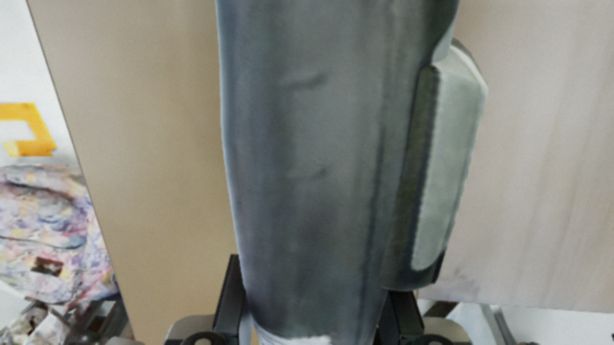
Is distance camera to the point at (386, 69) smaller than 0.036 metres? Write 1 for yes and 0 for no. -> 0
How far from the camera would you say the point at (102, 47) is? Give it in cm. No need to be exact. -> 18 centimetres, roughly.
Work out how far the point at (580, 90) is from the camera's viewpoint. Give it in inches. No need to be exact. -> That's 11 inches.
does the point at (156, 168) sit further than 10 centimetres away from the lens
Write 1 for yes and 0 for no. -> 1
